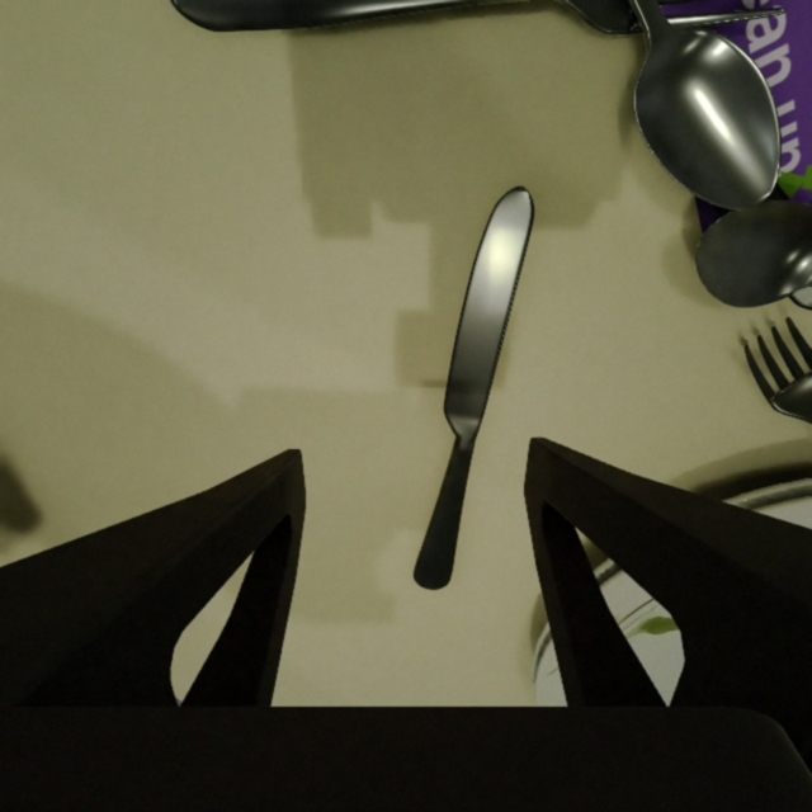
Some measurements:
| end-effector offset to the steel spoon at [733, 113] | 0.10 meters right, then 0.07 meters up, then 0.10 meters forward |
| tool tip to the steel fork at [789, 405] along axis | 0.12 meters |
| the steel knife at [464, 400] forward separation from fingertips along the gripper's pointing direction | 0.12 meters |
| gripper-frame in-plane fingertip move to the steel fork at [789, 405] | 0.17 meters right, then 0.05 meters down |
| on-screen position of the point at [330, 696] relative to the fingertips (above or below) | Below |
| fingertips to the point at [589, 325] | 0.14 meters |
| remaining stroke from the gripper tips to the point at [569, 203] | 0.11 meters |
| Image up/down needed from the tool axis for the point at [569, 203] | Up |
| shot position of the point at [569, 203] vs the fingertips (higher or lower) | Higher |
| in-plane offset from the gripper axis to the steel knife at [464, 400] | 0.02 meters right, then 0.04 meters down |
